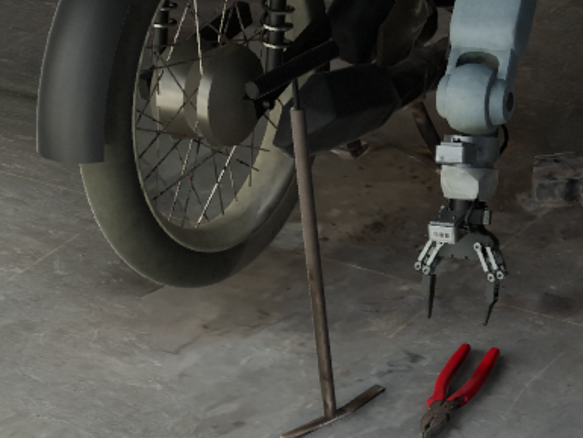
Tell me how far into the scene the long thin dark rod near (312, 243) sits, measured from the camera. 3.16 m
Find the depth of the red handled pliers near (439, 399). 3.27 m
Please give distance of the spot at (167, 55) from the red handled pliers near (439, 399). 0.62 m
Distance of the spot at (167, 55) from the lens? 3.41 m
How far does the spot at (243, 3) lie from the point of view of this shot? 3.60 m
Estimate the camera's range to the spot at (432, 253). 3.28 m
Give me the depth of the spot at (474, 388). 3.29 m
